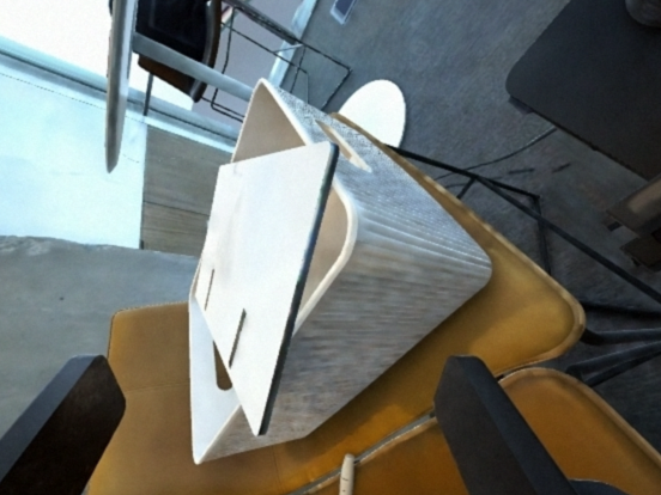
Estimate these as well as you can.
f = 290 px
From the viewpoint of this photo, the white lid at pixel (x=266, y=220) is 233 mm away.
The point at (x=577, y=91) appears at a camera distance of 240 mm.
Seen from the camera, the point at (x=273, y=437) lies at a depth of 338 mm.
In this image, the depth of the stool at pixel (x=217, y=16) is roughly 1367 mm.
